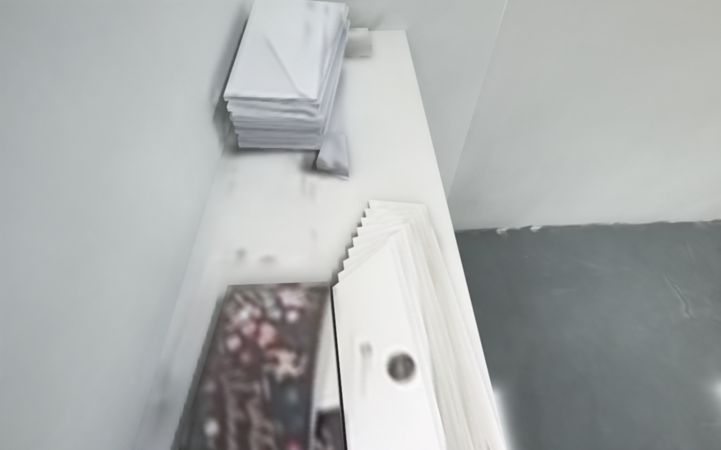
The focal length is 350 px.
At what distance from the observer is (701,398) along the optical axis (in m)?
1.095

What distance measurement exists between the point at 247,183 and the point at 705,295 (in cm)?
169.4

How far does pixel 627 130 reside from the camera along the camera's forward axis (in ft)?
3.459

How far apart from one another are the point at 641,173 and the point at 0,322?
1.576m

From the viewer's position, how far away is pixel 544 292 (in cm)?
130.6

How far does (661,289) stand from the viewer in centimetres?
130.9

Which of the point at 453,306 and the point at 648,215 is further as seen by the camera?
the point at 648,215

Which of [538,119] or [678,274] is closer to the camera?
[538,119]

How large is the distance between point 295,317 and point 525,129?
3.235ft

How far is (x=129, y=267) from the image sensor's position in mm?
257

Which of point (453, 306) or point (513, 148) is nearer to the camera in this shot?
point (453, 306)

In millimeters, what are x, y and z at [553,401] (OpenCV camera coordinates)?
(605, 552, 1093)

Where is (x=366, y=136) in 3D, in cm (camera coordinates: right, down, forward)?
(0.8, -11.4, 45.3)

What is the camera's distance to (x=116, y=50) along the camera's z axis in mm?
248

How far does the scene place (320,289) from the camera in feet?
0.996

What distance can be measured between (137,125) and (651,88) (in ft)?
3.943

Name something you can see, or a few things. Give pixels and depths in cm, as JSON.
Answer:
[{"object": "small grey packet", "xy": [333, 164], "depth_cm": 40.7}]

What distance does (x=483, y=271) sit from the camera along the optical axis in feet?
4.455
